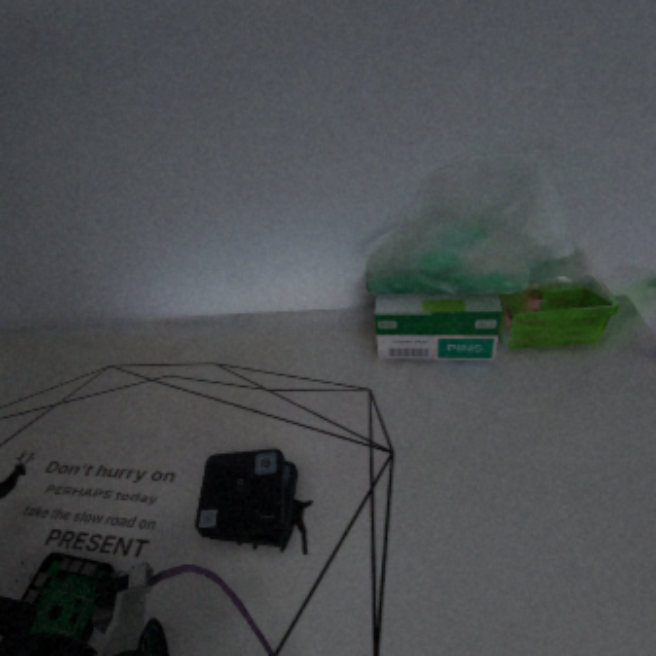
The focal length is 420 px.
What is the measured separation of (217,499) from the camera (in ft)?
1.786

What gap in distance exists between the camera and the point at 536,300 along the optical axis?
2.497 ft

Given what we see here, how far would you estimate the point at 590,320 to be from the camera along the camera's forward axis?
68.8 centimetres

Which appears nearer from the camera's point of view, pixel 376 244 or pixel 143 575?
pixel 143 575

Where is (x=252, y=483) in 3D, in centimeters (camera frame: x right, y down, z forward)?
(-10.3, 20.5, 55.6)

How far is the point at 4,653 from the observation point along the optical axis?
0.988ft

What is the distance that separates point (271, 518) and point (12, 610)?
0.270 meters

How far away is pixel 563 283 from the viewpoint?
73.7 cm

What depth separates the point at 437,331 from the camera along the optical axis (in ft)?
2.281

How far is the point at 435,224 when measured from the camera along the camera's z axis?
0.684 meters

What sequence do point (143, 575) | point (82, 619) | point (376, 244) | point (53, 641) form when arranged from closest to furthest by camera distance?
point (53, 641), point (143, 575), point (82, 619), point (376, 244)

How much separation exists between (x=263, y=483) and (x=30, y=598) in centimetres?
32.5

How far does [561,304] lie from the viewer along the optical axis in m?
0.766

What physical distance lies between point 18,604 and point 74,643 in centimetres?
10.5

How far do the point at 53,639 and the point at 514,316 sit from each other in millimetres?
669

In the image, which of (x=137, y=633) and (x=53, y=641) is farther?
(x=137, y=633)

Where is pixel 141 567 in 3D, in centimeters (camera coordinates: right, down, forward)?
(-16.8, 21.4, 36.5)

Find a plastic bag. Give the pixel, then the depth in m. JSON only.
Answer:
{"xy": [450, 220], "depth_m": 0.683}
